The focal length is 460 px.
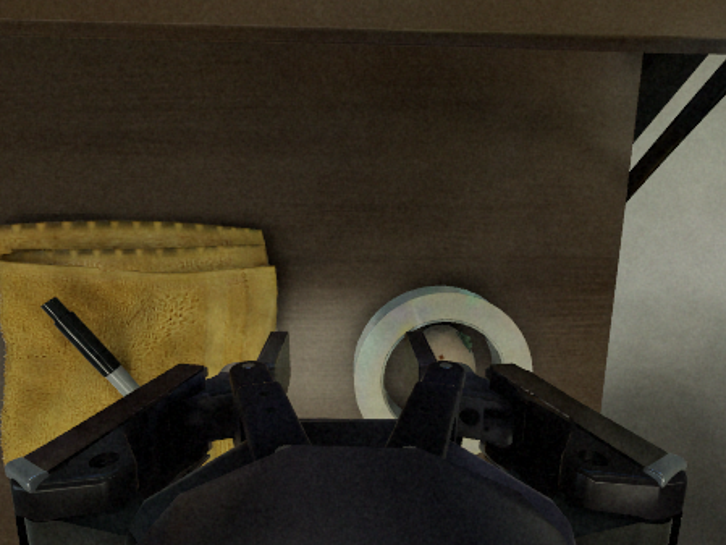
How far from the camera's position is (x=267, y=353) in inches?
6.33

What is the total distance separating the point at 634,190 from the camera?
0.299 meters

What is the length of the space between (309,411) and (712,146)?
1.126 meters

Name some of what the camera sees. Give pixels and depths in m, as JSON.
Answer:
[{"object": "white masking tape roll", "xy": [481, 312], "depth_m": 0.285}]

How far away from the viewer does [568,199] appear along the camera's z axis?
301 mm

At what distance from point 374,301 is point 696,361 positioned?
112.0 cm

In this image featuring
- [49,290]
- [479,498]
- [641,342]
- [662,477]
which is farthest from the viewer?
[641,342]

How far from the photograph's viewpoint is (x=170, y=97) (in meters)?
0.280

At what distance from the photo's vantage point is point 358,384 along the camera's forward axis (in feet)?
0.944

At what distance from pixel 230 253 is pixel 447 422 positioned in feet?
0.687

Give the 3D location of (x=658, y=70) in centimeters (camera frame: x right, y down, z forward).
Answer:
(18.1, -12.4, 28.9)

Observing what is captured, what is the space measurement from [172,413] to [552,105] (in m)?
0.278

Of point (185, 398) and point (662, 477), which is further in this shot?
point (185, 398)

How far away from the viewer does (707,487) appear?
114.8 centimetres

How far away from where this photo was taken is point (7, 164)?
281mm

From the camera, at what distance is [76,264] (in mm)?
274

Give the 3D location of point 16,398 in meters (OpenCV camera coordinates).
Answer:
(-0.218, 0.079, 0.278)

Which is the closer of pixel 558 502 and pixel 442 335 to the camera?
pixel 558 502
